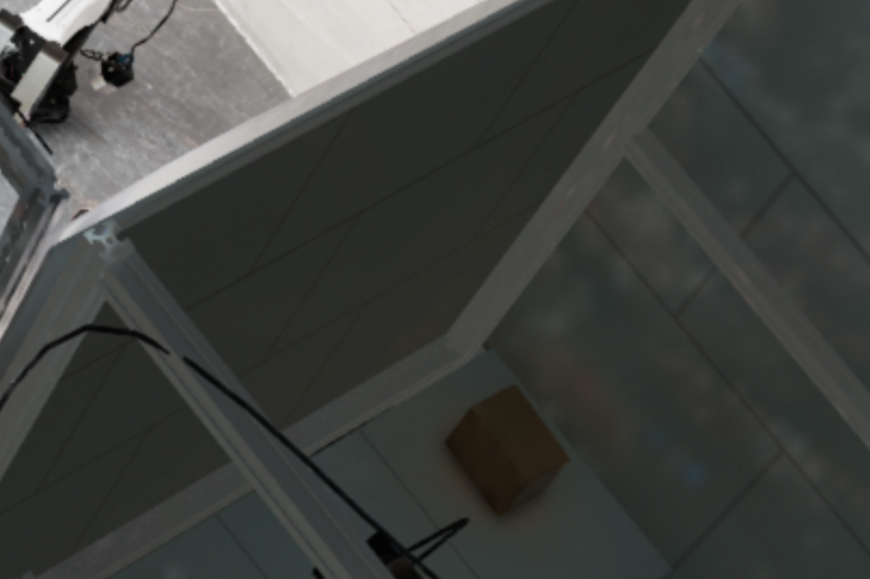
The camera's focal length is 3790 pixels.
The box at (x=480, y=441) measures 0.4 ft across.
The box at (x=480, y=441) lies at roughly 15.0 ft from the camera.
